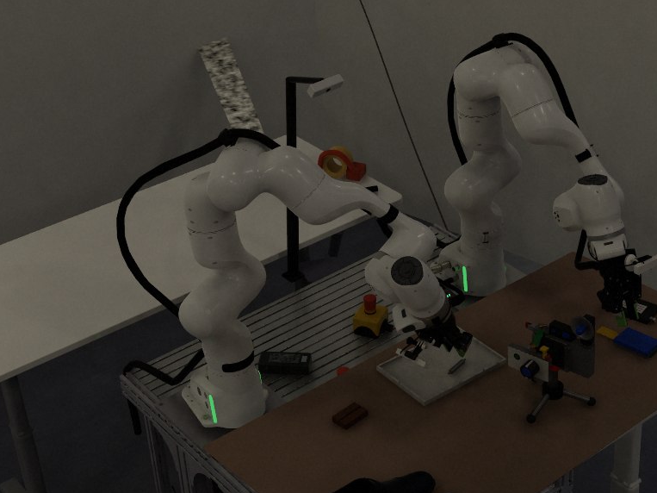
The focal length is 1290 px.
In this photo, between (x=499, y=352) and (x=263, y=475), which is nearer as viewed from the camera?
(x=263, y=475)

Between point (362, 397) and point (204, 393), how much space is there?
436mm

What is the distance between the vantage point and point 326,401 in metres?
2.956

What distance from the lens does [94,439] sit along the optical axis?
4.289 m

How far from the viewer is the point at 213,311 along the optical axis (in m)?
2.829

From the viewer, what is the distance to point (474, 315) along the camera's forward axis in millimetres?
3210

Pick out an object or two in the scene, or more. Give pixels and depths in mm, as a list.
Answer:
- emergency stop button [371, 313]: 3365 mm
- dark brown block [355, 416]: 2871 mm
- grey rectangular plate [545, 366]: 2739 mm
- power brick [287, 367]: 3252 mm
- rectangular block [643, 348]: 3008 mm
- tape dispenser [329, 168]: 3973 mm

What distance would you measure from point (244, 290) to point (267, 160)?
35.5cm

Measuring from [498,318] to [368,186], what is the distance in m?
0.862

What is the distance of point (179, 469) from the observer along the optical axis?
320.4 cm

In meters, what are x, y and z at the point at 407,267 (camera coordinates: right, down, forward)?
(0.166, 0.044, 2.696)

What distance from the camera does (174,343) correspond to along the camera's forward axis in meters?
4.728

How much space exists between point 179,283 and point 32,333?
415 mm

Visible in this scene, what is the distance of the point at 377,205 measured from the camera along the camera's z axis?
276.5 cm

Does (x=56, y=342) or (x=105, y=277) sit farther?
(x=105, y=277)

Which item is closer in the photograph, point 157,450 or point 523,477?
point 523,477

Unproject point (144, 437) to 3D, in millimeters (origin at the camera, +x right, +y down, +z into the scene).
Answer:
(-611, 632, 4277)

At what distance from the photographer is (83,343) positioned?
3.328 metres
